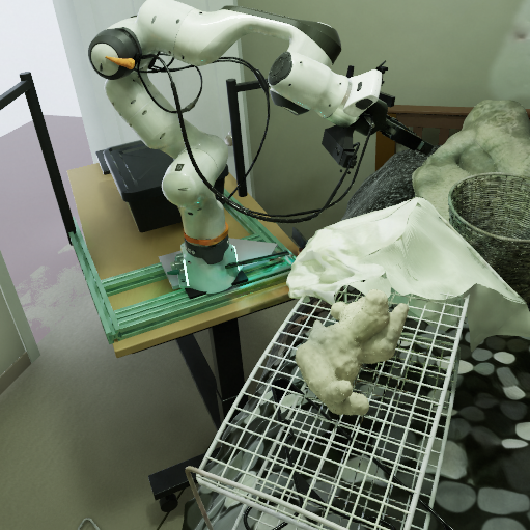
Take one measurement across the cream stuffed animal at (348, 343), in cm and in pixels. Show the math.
Real size ≈ 15.9 cm
Edge pixels: (322, 402), (374, 288)
Size in the image = √((374 − 322)² + (402 − 288)²) = 125 px
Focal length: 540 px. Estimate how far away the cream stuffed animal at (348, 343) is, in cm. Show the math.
Distance = focal length × real size / size in the image = 540 × 15.9 / 125 = 68.7 cm
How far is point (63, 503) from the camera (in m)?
1.887
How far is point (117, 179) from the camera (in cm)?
173.6
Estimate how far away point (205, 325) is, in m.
1.422
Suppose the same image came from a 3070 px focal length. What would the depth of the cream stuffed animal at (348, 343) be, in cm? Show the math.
Distance = focal length × real size / size in the image = 3070 × 15.9 / 125 = 390.5 cm
